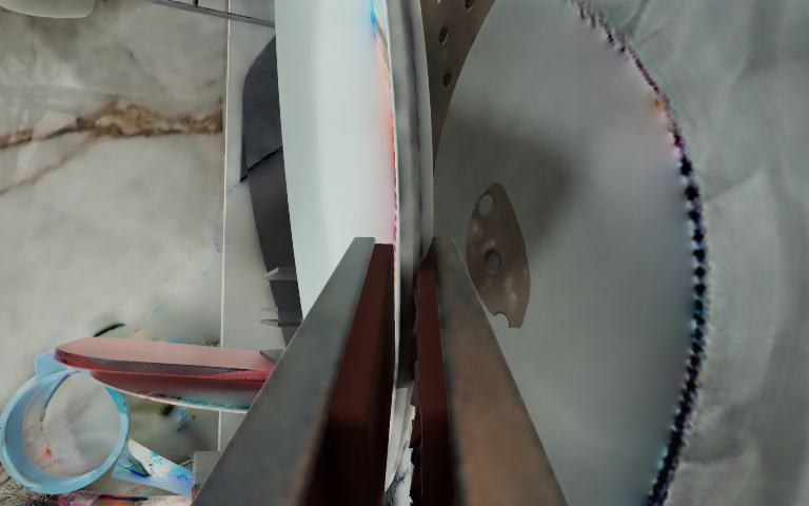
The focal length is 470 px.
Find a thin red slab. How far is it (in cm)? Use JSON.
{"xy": [215, 357], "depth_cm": 31.1}
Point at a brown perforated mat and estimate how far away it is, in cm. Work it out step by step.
Location: (509, 275)
Endpoints: (485, 190), (506, 318)
Span in pixels = sqrt((506 - 485)^2 + (318 - 190)^2) = 130 px
True span: about 5.8 cm
Depth = focal length * true span / span in pixels = 470 * 5.8 / 130 = 21.0 cm
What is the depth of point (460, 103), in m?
0.216
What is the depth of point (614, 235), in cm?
14.7
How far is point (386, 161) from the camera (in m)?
0.112
